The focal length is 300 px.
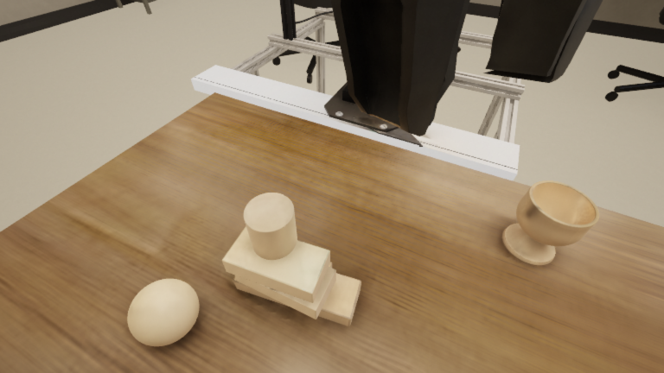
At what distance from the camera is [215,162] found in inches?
13.17

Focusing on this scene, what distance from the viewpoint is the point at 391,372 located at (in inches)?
7.69

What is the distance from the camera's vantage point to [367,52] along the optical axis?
0.229 ft

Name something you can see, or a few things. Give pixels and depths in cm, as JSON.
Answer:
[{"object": "wooden block", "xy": [306, 269], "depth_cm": 18.1}, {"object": "wooden cup", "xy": [545, 206], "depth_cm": 25.0}, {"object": "wooden cylinder", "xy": [277, 239], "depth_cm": 17.1}, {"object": "wooden ball", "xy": [163, 325], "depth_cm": 18.1}]

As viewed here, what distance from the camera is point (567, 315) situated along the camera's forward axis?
22.2cm

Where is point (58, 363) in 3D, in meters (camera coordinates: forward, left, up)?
(0.196, 0.179, -0.116)

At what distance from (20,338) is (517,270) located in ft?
1.215

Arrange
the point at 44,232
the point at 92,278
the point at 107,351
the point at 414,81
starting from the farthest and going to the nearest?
the point at 44,232 > the point at 92,278 > the point at 107,351 > the point at 414,81

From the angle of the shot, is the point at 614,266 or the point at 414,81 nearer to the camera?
the point at 414,81

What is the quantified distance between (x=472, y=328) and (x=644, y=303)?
13.9 centimetres

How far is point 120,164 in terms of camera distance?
13.01 inches

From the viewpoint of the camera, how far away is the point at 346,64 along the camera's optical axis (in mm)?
70

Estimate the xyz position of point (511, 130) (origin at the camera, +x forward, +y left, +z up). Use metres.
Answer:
(0.442, -0.264, 0.082)

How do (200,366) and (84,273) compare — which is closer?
(200,366)

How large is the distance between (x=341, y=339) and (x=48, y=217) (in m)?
0.289

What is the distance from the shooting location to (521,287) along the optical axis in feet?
0.779

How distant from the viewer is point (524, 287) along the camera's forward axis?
0.237m
